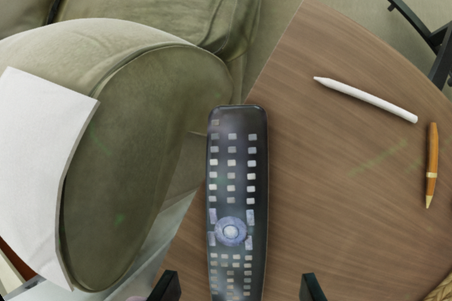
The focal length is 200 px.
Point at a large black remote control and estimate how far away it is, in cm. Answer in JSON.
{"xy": [242, 249], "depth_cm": 15.4}
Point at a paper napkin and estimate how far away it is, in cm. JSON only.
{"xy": [19, 125], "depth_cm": 6.2}
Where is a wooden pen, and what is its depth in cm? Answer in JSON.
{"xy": [430, 171], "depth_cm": 16.1}
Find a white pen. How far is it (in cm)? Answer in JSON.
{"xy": [337, 87], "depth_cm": 17.0}
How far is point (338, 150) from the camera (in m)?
0.177
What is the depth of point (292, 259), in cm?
17.7
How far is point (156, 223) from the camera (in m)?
0.339
